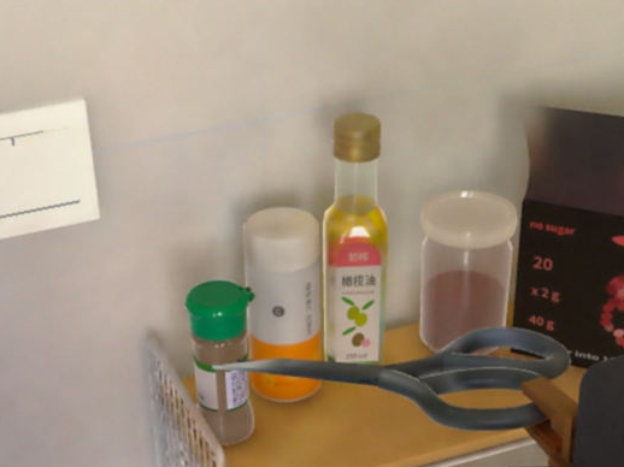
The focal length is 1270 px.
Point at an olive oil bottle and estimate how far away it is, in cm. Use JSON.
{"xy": [363, 306], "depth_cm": 89.2}
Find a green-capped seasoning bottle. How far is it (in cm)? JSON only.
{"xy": [223, 313], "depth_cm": 81.0}
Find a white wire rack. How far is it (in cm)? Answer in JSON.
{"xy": [387, 443], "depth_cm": 86.8}
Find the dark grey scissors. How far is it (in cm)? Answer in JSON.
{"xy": [424, 377], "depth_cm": 67.6}
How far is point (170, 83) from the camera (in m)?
0.836
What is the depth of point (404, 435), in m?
0.875
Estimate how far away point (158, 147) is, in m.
0.856
